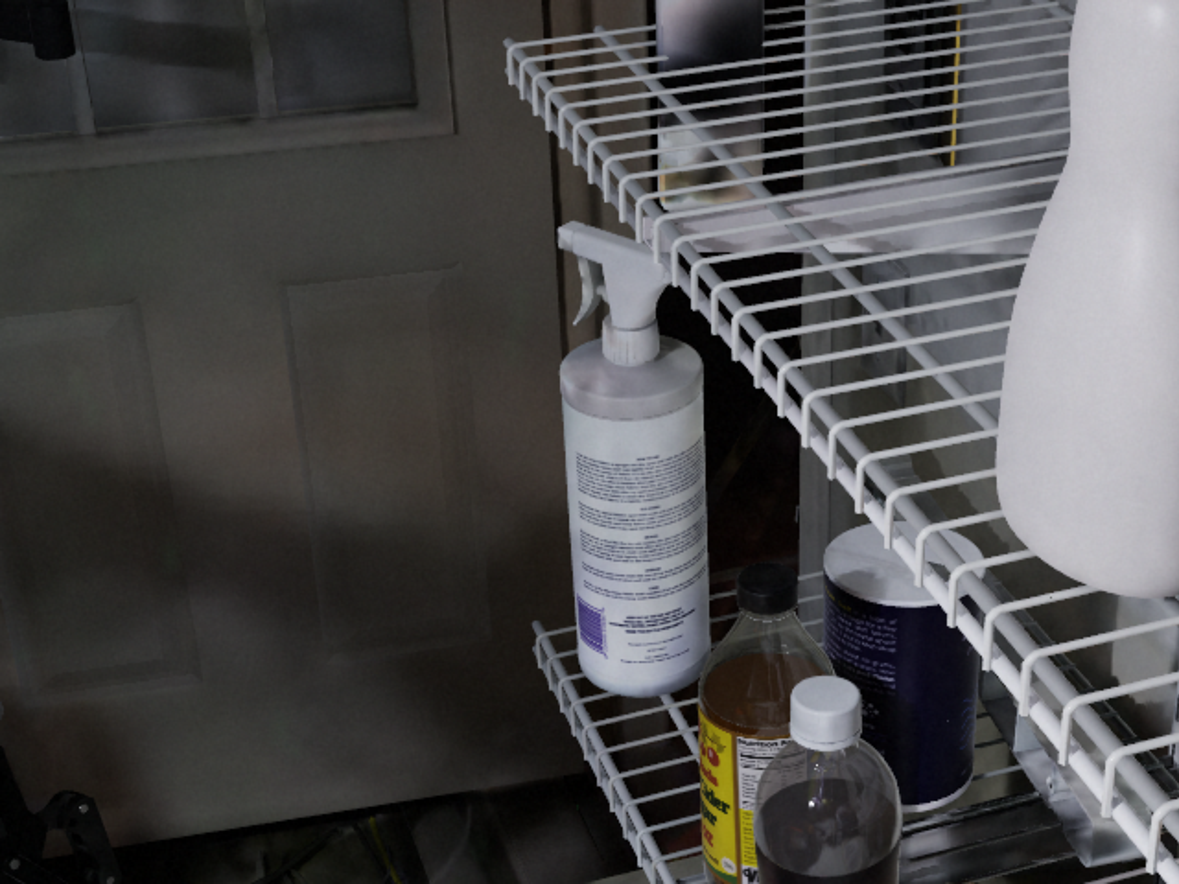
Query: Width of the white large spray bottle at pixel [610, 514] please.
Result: About 8.0 cm
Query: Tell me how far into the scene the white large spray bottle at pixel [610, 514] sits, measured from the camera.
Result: About 118.3 cm
